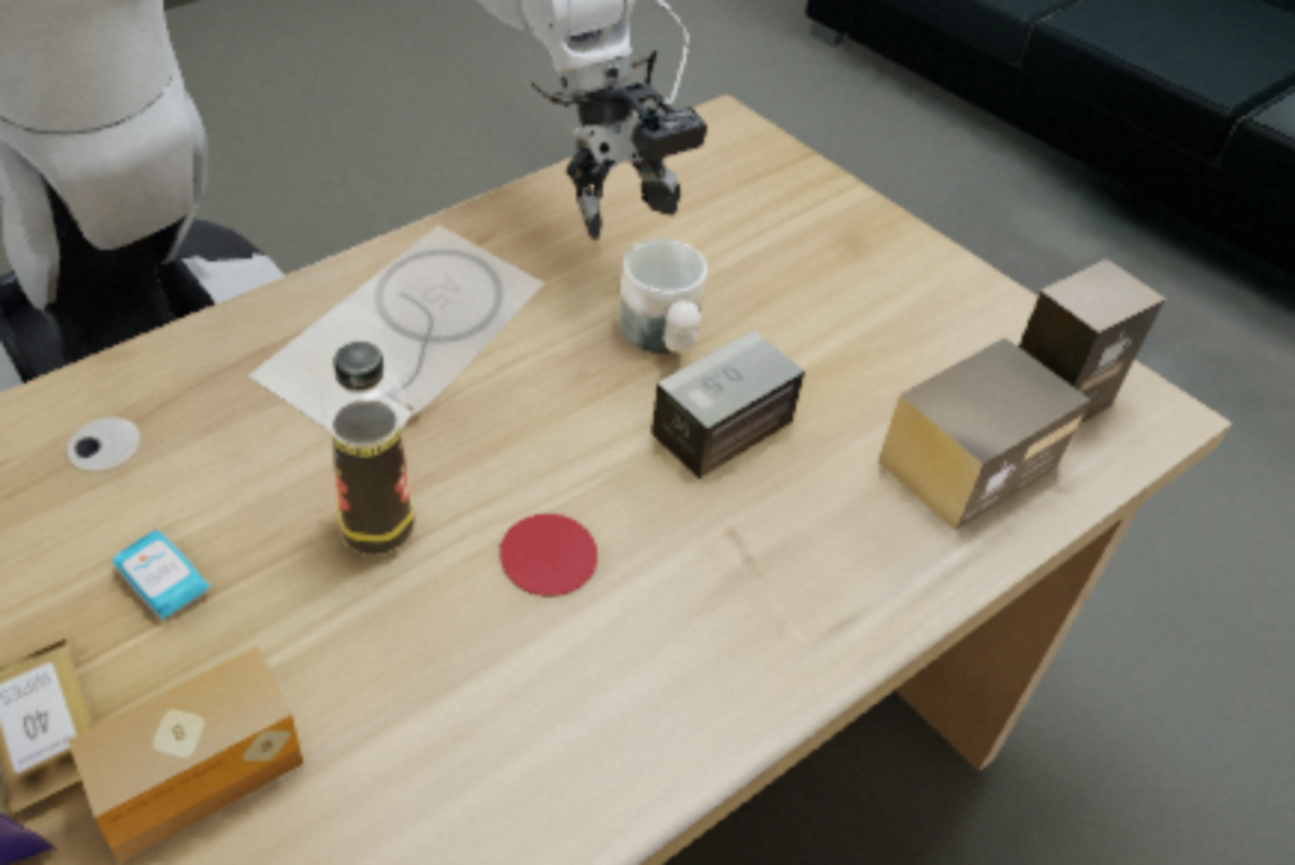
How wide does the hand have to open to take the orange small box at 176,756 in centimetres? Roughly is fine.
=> Approx. 10 cm.
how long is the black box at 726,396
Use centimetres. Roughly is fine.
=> Approx. 16 cm.
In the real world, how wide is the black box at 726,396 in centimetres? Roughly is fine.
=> Approx. 10 cm.
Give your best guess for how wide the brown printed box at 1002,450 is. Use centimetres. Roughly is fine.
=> Approx. 18 cm.
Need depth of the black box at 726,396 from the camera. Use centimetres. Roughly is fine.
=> Approx. 114 cm.
